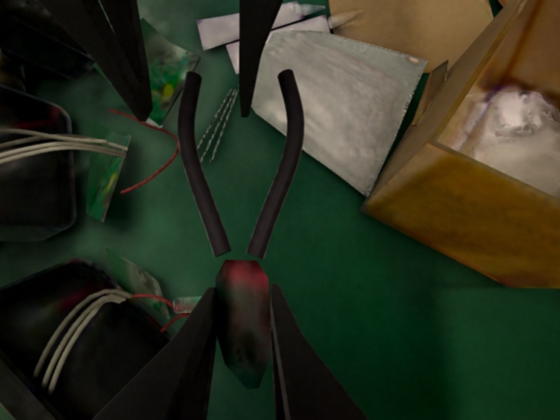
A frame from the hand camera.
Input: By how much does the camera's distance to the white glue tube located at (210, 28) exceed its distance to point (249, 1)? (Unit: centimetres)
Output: 23.4
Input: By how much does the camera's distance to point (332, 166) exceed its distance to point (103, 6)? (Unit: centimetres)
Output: 18.2
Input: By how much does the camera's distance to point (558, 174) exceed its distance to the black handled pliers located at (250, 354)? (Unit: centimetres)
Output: 11.7
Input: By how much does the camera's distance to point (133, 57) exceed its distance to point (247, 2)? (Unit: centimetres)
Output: 3.3
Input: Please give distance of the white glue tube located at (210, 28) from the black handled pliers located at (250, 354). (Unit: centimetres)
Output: 33.1
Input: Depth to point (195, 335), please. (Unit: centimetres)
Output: 9.3
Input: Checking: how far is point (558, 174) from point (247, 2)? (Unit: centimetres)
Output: 25.6
